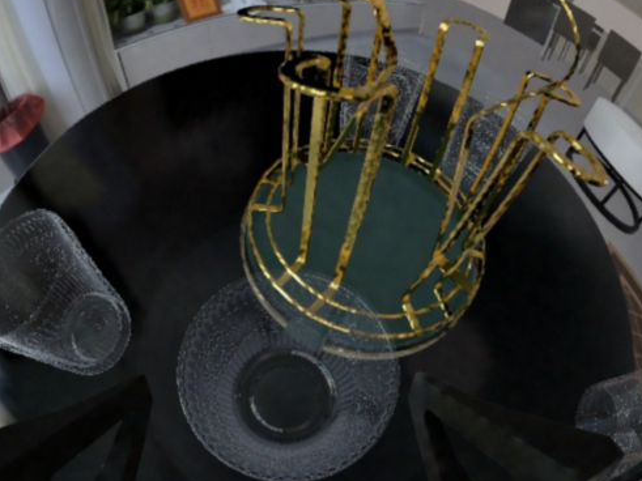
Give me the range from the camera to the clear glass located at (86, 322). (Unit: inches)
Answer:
5.0in
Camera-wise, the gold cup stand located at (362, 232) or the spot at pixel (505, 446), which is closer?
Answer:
the spot at pixel (505, 446)
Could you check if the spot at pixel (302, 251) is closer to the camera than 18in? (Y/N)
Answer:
Y
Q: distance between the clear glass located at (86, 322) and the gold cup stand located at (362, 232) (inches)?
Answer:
8.2in
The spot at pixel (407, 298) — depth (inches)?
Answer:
7.4in
